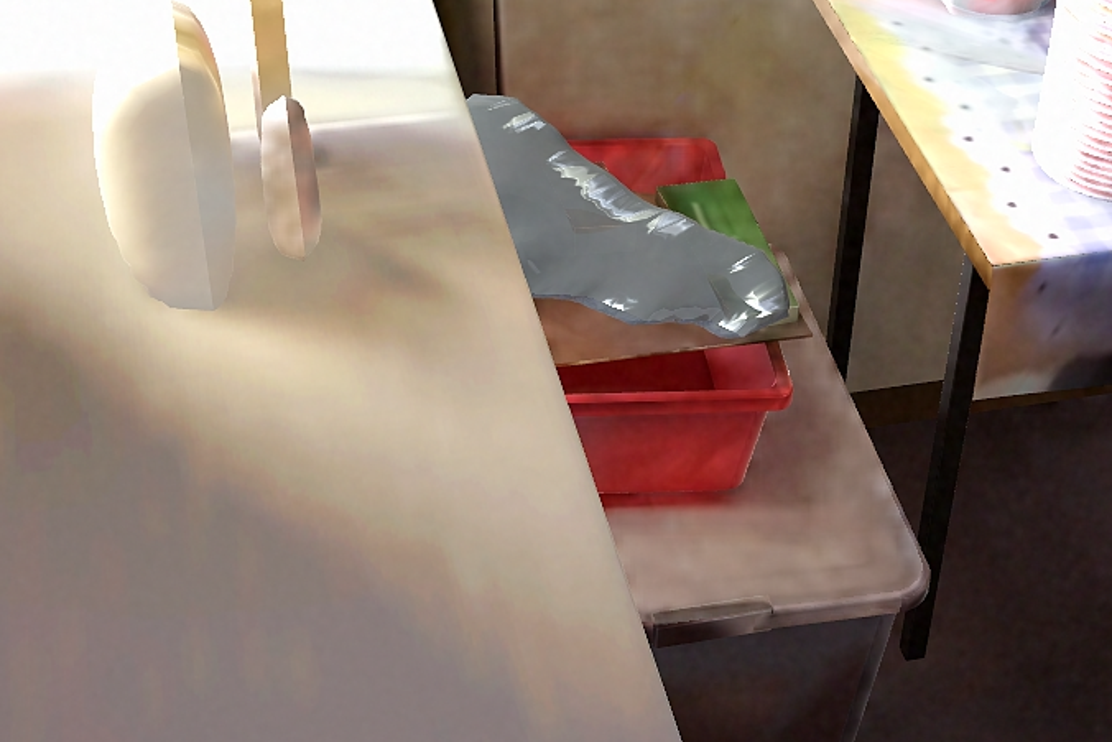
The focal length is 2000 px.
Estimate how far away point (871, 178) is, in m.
2.35
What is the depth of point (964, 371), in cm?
209.2
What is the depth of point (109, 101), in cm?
121.7
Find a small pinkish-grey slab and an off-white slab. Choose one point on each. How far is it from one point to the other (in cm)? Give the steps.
Small pinkish-grey slab: at (290, 231), depth ~ 124.5 cm
Off-white slab: at (142, 170), depth ~ 121.1 cm
Offset across the image ~ 9.0 cm
Depth offset = 124.5 - 121.1 = 3.4 cm
Total distance = sqrt(offset across the image**2 + depth offset**2) = sqrt(9.0**2 + 3.4**2) = 9.6 cm
